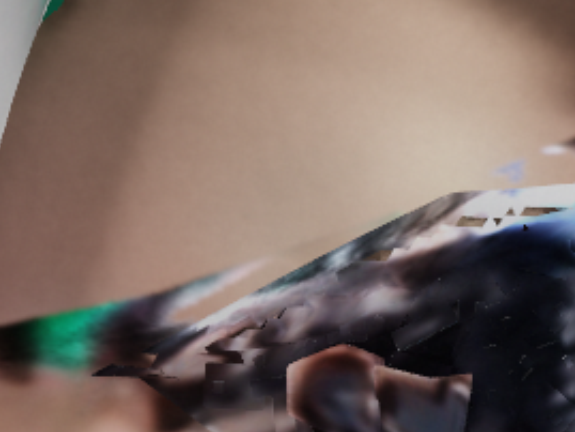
Range to pixel (552, 356)? (Unit: inches) Round it. Number only.
Answer:
6
For my depth test, please say which of pixel (5, 39) and pixel (411, 257) is the farther object.
Answer:
pixel (411, 257)
If you measured straight from pixel (554, 345) to pixel (176, 405) with a ruler, what would you get? (Unit: inches) Round it. Number only.
Answer:
5
Determine the distance from pixel (552, 356) to pixel (5, 39). (Unit: inches) Round it. Number only.
Answer:
7
From pixel (411, 257), how far is pixel (456, 319)? (Unit: inches) Round it. Number only.
Answer:
1
Compute the depth of pixel (445, 422) in camera coordinates. (Unit: inches) Round it. Number only.
Answer:
6
Depth of pixel (176, 405) from the viewer? (Unit: inches) Round it. Number only.
Answer:
7
